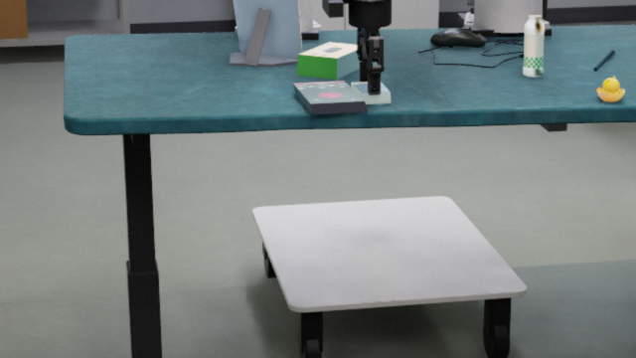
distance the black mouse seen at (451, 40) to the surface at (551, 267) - 1.08 metres
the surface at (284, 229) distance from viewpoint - 3.44 metres
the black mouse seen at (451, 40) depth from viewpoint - 2.81 metres
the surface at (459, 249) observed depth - 3.30 metres
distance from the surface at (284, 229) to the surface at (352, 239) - 0.18 metres
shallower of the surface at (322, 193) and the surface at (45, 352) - The surface at (45, 352)
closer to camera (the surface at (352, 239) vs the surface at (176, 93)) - The surface at (176, 93)
